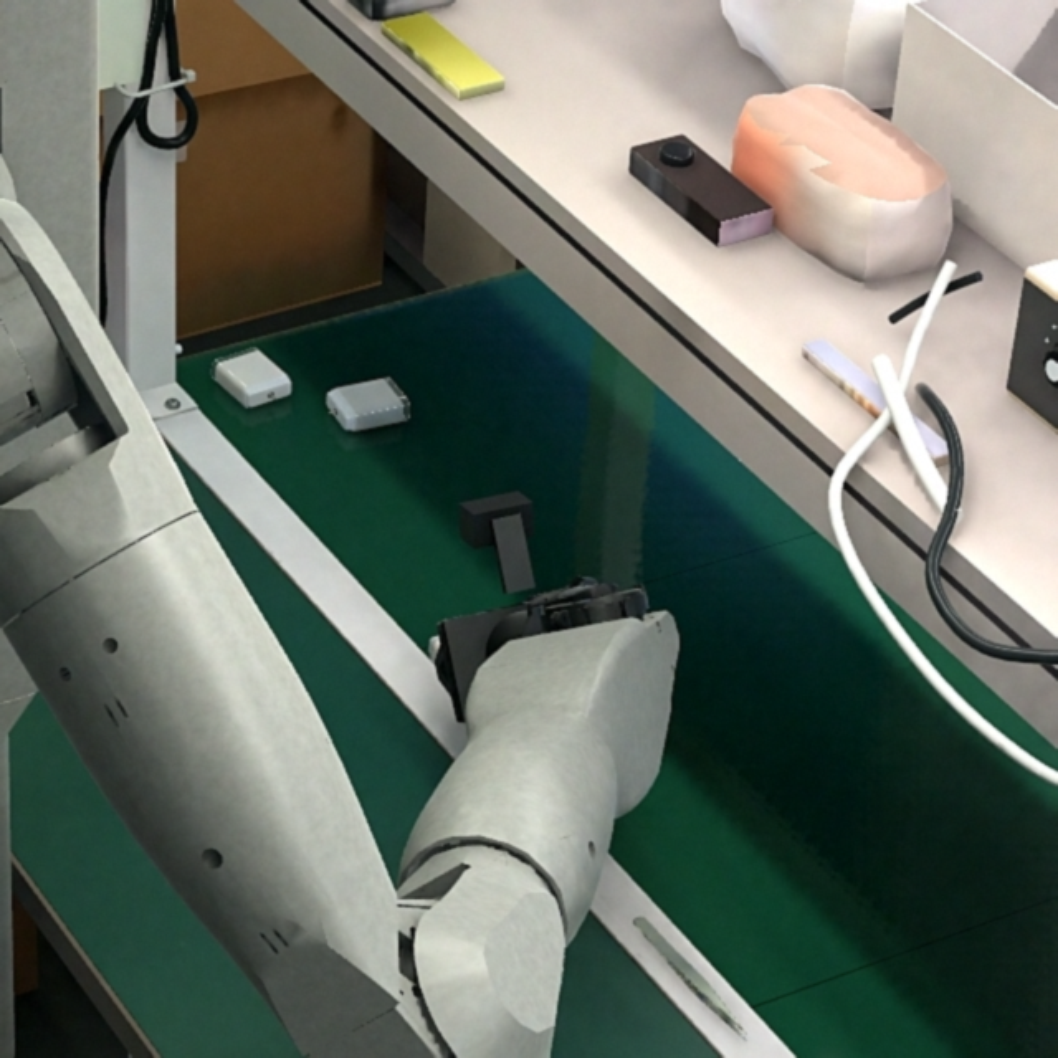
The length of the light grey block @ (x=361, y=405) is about 0.06 m.
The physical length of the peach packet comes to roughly 0.15 m.
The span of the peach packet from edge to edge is 0.09 m.
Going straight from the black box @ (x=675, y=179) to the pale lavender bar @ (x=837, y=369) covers 0.21 m.
